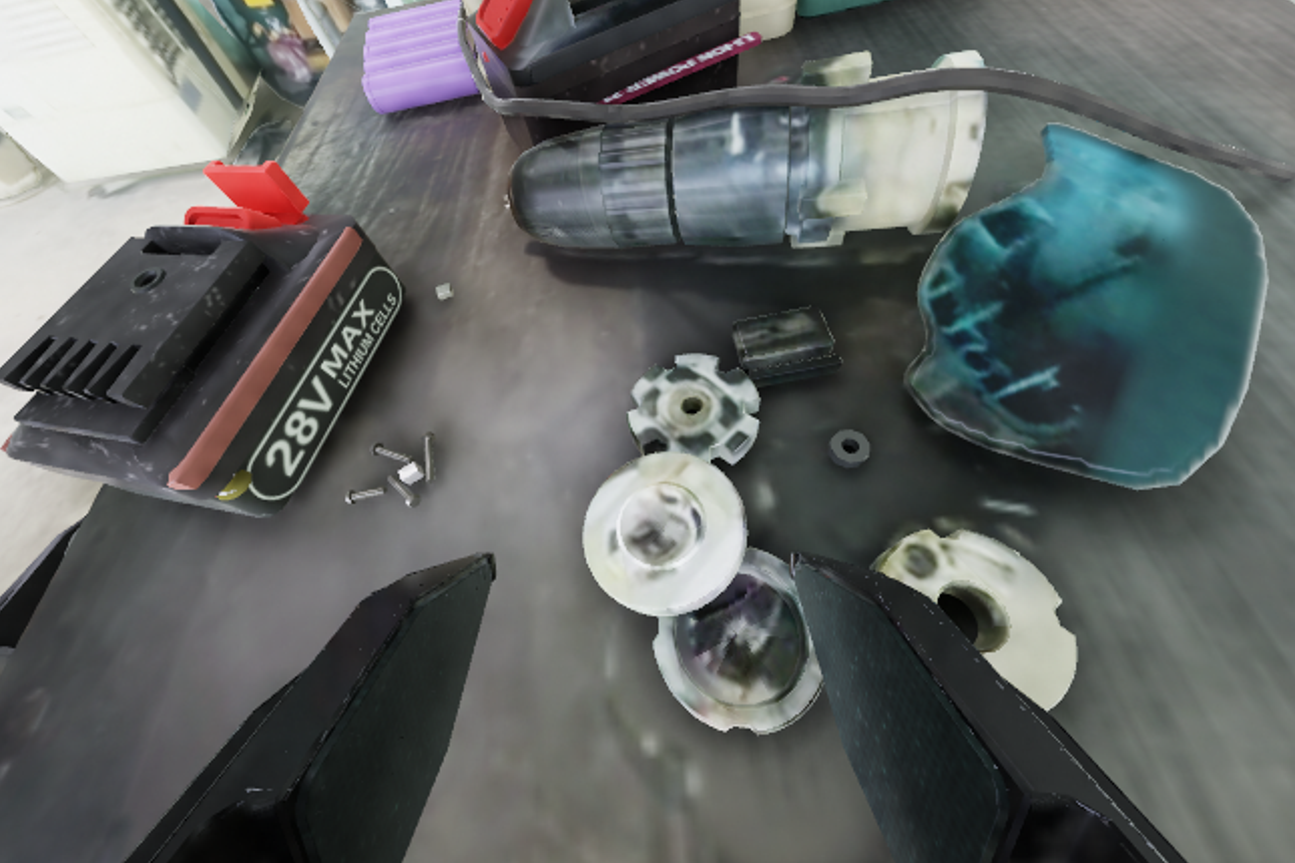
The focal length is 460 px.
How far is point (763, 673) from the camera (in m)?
0.114
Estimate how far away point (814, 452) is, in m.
0.141
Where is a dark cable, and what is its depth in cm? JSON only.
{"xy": [1059, 93], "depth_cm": 12.4}
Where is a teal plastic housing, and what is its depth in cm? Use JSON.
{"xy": [1024, 346], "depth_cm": 12.6}
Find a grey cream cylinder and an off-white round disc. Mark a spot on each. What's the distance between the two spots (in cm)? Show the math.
Grey cream cylinder: at (898, 177), depth ≈ 14.0 cm
Off-white round disc: at (657, 520), depth ≈ 12.8 cm
Offset in the image plane ≈ 12.5 cm
Depth offset = 14.0 − 12.8 = 1.2 cm
Total distance = √(offset in the image plane² + depth offset²) = √(12.5² + 1.2²) = 12.6 cm
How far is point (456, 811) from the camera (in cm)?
11.0
